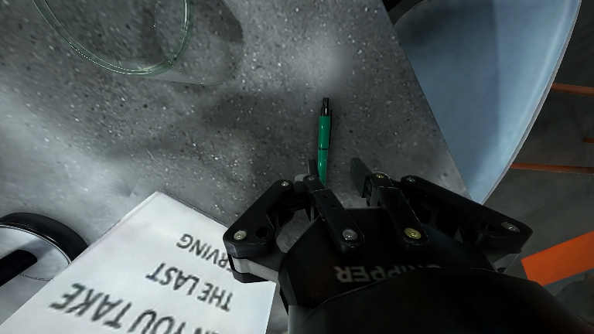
Query: Would you say the surface at (116, 173) is left or right of the gripper? Tell me briefly.
Result: From what I can see, left.
Query: Distance of the surface at (116, 173) from the lens? Use inches. Answer in a sentence.
Result: It's about 8.6 inches away.
Query: Quick one: lateral offset from the jaws to the green pen? Use inches. Tell me briefly.
Result: Should be 0.2 inches to the left.
Query: Determine the axial distance between the fingertips and the surface at (120, 150). Use inches. Answer in a sentence.
Result: I'd say 1.7 inches.
Query: left or right to line up w/ the surface at (120, 150)? Tell me briefly.
Result: Left, I think.
Query: left or right of the gripper, the surface at (452, 10)? Answer in a sentence.
Result: The answer is right.
